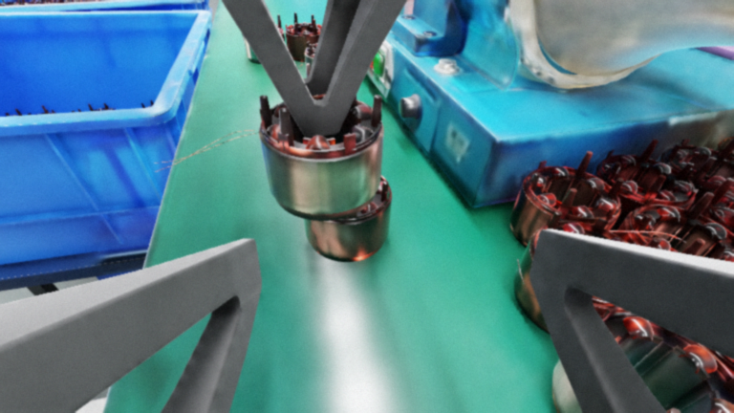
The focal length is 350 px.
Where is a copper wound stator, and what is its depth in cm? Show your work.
Pixel: (307, 180)
Opposite edges: (263, 157), (382, 157)
Size in the image = 382 - 263 = 119 px
Real size ≈ 4.5 cm
Distance = focal length * real size / size in the image = 350 * 4.5 / 119 = 13.2 cm
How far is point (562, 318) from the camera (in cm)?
7.3
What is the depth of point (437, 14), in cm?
28.6
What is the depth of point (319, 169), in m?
0.12
